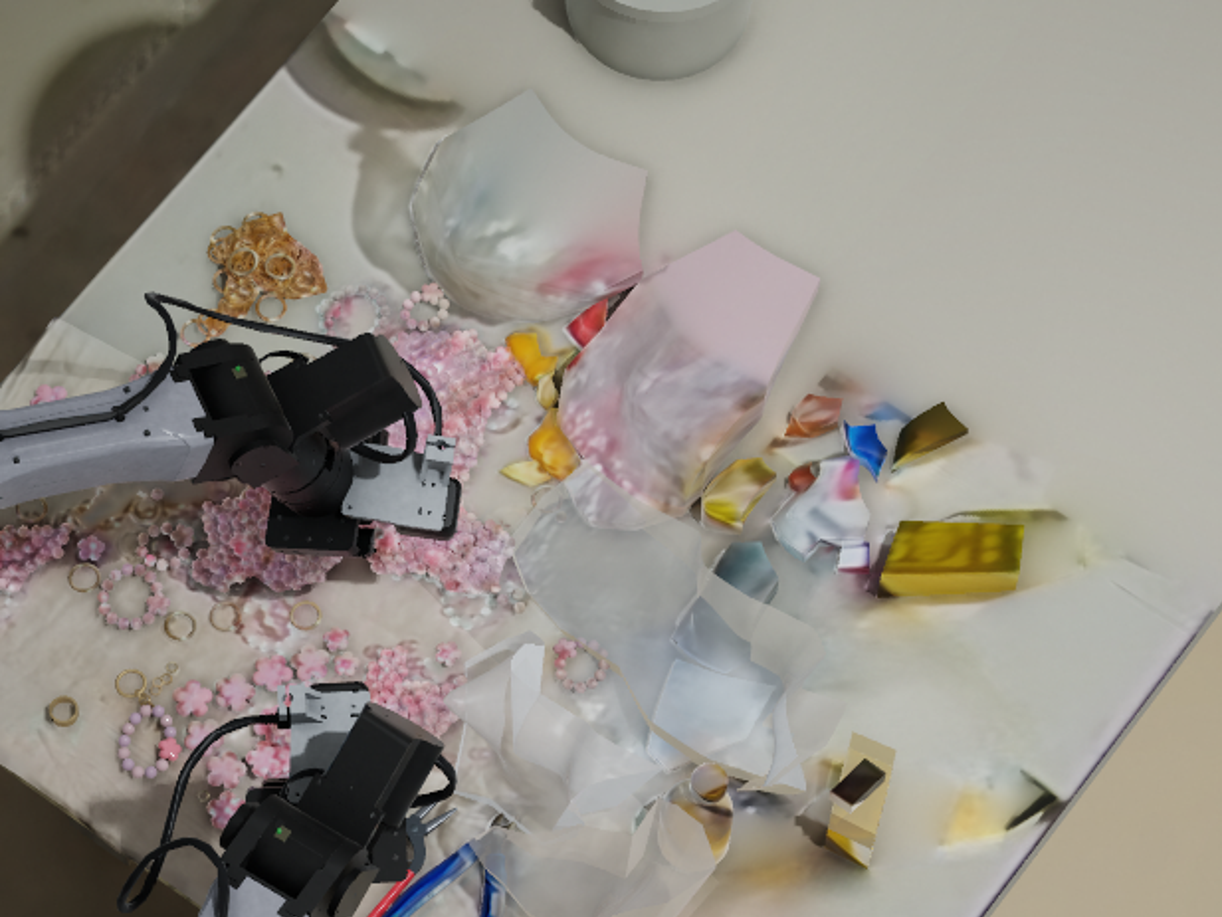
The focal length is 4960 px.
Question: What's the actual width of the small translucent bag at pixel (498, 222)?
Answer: ~0.18 meters

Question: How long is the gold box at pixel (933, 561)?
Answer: ~0.10 meters

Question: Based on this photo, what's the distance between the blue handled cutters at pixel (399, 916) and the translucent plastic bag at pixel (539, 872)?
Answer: ~0.10 meters

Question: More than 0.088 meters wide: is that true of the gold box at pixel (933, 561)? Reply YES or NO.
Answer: NO

